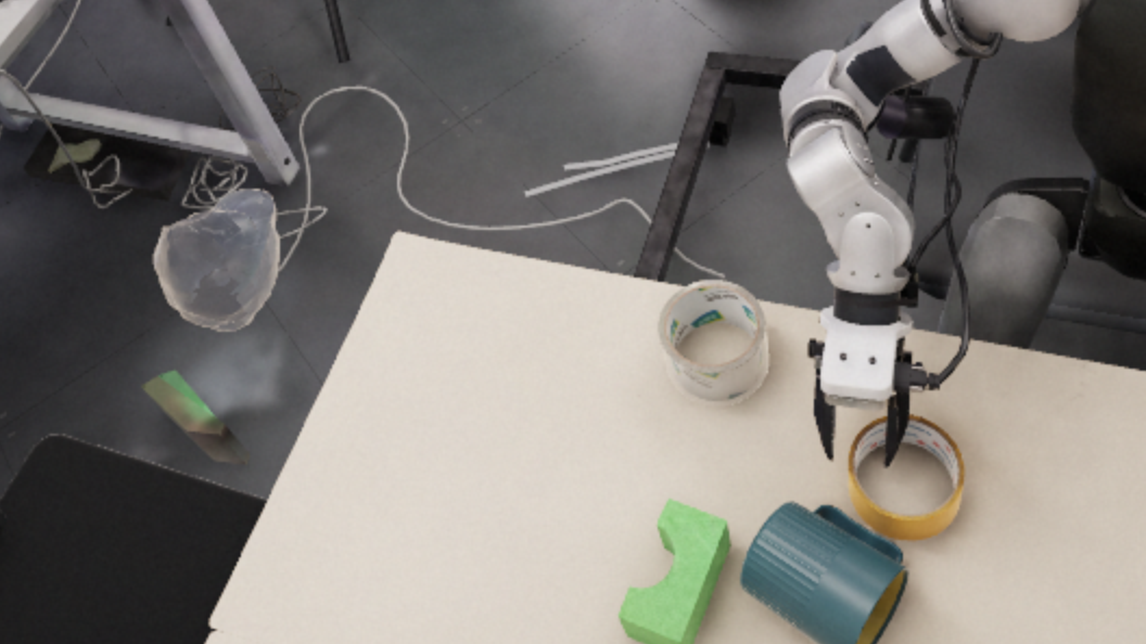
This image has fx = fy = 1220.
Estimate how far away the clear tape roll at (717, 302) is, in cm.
103.5
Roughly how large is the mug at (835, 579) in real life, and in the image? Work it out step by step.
Physical span ≈ 12.4 cm
Edge pixels: (761, 525), (890, 620)
Apparent span = √((890 − 761)² + (620 − 525)²) = 160 px
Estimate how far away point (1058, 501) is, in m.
0.941
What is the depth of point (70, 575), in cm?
138.0
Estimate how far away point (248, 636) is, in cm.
99.3
